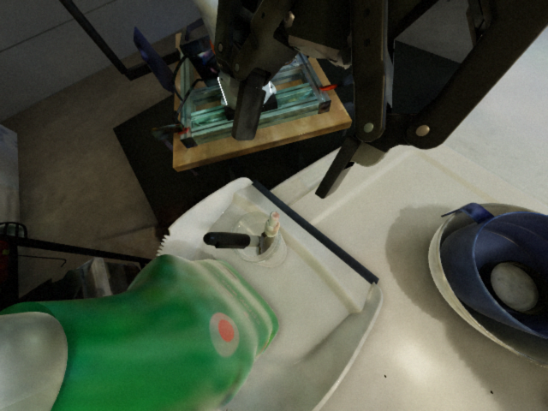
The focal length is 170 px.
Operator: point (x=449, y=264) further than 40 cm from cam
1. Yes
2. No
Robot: 2
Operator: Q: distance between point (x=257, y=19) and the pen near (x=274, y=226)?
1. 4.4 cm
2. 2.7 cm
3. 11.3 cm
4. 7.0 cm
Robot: 3
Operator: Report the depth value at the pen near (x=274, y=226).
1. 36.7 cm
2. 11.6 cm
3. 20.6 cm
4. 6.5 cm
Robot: 2
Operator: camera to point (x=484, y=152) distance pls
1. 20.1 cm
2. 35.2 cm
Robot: 2
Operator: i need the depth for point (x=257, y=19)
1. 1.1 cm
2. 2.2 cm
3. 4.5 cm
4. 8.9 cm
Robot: 4
